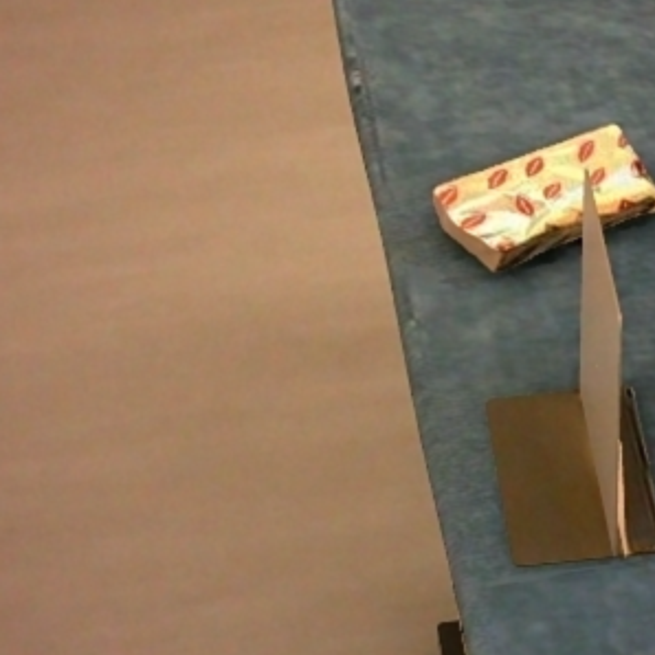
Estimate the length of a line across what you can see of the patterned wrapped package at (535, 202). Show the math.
Actual size ≈ 14.2 cm
Edges: (450, 235), (641, 162)
Apparent size = sqrt((641 - 450)^2 + (235 - 162)^2) = 204 px
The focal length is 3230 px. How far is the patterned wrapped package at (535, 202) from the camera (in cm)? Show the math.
Depth = focal length * actual size / apparent size = 3230 * 14.2 / 204 = 224.8 cm
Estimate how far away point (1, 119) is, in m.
3.44
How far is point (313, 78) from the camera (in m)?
3.50
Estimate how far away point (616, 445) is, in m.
1.87
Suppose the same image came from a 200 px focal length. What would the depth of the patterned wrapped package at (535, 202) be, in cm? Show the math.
Depth = focal length * actual size / apparent size = 200 * 14.2 / 204 = 13.9 cm
